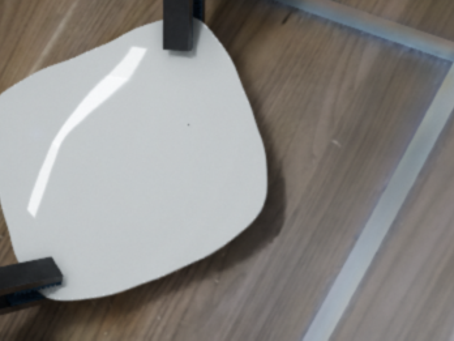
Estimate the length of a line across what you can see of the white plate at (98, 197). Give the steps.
Physical span ≈ 21.7 cm
Opposite edges: (2, 211), (252, 111)
Apparent span = √((252 - 2)² + (211 - 111)²) = 269 px
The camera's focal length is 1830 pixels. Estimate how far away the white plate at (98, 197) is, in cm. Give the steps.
Distance = focal length · physical span / apparent span = 1830 · 21.7 / 269 = 147.6 cm
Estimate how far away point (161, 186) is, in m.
1.449
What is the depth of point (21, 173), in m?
1.484
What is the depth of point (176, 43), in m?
1.470
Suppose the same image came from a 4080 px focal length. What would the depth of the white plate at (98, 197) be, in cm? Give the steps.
Distance = focal length · physical span / apparent span = 4080 · 21.7 / 269 = 329.1 cm
